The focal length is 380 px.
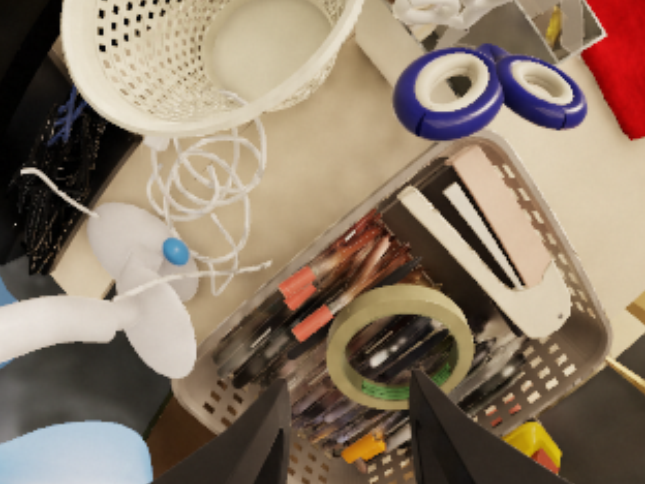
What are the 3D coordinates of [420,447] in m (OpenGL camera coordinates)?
(0.025, -0.054, -0.089)

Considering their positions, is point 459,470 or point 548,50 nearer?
point 459,470

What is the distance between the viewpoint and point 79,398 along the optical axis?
0.275m

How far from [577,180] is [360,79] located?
19.9 centimetres

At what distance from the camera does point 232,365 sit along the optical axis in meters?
0.287

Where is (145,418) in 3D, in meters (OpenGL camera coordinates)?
(-0.175, -0.163, -0.317)

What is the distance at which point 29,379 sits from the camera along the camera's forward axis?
0.803ft

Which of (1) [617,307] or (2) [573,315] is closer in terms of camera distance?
(2) [573,315]

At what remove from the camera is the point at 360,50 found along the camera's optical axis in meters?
0.266

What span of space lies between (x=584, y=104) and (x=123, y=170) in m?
0.330

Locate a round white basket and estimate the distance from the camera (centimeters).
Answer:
(257, 50), 26.8 centimeters

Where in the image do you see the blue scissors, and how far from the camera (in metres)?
[478, 104], 0.108 metres

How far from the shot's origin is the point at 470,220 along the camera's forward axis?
22.9cm

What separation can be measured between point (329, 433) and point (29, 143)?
1.244 ft

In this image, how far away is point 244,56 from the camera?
0.270 meters

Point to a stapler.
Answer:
(449, 199)

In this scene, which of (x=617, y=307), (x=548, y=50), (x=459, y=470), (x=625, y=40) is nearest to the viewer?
(x=459, y=470)

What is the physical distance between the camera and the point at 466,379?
0.276 metres

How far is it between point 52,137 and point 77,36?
15.4cm

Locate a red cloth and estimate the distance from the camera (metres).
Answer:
(635, 25), 0.214 metres

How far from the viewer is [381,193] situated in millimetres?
217
